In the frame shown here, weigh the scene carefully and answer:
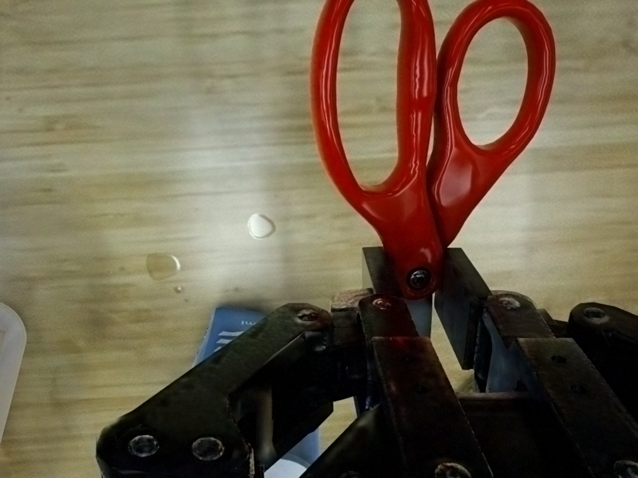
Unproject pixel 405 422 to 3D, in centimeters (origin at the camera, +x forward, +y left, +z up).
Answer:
(8.3, -1.3, -2.8)

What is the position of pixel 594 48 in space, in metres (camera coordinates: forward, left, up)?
(0.260, -0.134, 0.093)

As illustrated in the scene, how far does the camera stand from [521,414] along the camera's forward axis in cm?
9.5

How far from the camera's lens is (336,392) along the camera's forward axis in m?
0.125

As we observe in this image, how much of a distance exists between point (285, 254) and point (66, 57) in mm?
142

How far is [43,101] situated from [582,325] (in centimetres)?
25.1

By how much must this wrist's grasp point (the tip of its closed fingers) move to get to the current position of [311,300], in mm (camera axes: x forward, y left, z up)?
(121, 33, -22)

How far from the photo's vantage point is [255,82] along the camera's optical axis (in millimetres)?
259

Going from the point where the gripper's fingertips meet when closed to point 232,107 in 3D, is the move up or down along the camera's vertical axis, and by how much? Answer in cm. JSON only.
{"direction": "up", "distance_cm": 7.7}

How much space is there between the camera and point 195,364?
0.246m

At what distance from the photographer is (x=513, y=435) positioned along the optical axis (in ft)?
0.294

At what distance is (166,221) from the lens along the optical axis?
278 millimetres

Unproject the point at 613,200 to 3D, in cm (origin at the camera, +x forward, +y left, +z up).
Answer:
(28.5, -15.6, 2.0)

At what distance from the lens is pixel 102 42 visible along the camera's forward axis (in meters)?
0.251

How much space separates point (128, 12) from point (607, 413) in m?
0.248

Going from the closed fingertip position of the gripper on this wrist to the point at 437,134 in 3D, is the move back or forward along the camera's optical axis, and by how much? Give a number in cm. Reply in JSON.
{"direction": "back", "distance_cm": 1.8}

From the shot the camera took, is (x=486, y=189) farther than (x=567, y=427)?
Yes

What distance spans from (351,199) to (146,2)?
16.2cm

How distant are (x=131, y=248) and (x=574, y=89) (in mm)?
240

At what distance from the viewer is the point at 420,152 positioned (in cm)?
15.0

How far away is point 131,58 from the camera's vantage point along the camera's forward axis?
25.3 cm

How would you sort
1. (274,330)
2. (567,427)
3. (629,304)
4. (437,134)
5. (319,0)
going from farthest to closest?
(629,304) > (319,0) > (437,134) > (274,330) > (567,427)

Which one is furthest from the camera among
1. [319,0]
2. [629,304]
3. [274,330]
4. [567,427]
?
[629,304]

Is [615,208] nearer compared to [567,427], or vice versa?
[567,427]

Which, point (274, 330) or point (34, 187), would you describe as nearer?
point (274, 330)

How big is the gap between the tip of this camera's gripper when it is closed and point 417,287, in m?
0.008

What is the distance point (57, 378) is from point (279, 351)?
247mm
